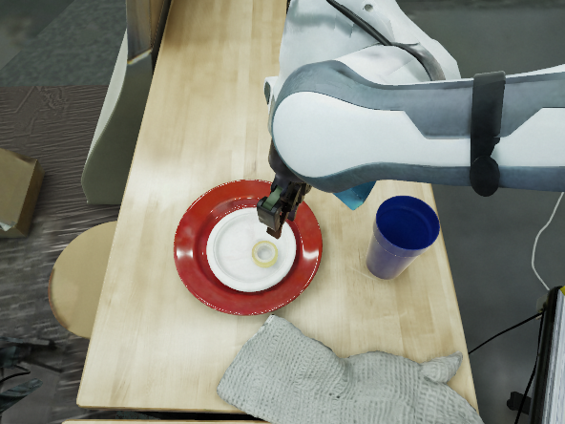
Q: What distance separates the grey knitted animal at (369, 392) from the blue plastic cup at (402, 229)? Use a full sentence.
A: The distance separating the grey knitted animal at (369, 392) and the blue plastic cup at (402, 229) is roughly 25.2 centimetres.
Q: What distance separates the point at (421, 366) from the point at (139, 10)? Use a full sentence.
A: The distance separating the point at (421, 366) and the point at (139, 10) is roughly 92.2 centimetres.
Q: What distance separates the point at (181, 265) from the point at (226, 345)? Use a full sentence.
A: The distance separating the point at (181, 265) and the point at (226, 345) is roughly 15.0 centimetres.
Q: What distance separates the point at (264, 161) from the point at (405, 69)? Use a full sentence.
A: The distance separating the point at (264, 161) and the point at (405, 69) is roughly 52.8 centimetres.
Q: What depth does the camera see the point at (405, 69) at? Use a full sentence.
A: In camera coordinates, the point at (405, 69) has a depth of 32.1 centimetres.
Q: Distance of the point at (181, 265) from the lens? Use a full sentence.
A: The camera's distance to the point at (181, 265) comes out to 69.3 centimetres.
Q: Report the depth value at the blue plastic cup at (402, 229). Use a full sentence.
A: The distance from the camera to the blue plastic cup at (402, 229) is 68.7 centimetres.
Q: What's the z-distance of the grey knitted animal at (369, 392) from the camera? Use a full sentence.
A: The depth of the grey knitted animal at (369, 392) is 61.1 centimetres.
